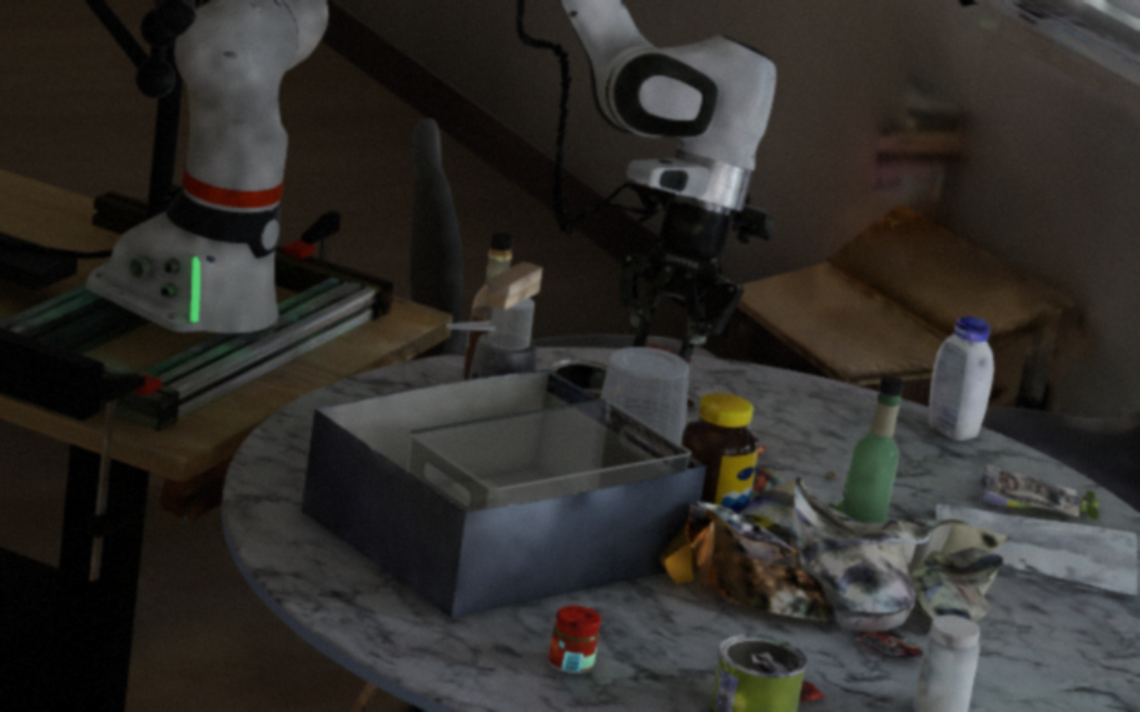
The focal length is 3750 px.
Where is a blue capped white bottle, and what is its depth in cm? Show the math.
Pixel: (962, 358)
Endpoints: (950, 437), (969, 341)
Span in pixels = sqrt((969 - 950)^2 + (437 - 341)^2) = 98 px
Actual span: about 11.6 cm
Depth = focal length * actual span / span in pixels = 3750 * 11.6 / 98 = 443.9 cm
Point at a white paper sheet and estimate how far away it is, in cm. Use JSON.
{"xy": [1075, 552], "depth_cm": 400.8}
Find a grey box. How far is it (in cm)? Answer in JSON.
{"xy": [374, 470], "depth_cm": 375.2}
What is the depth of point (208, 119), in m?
4.150
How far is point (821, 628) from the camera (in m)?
3.778
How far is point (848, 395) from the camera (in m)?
4.376
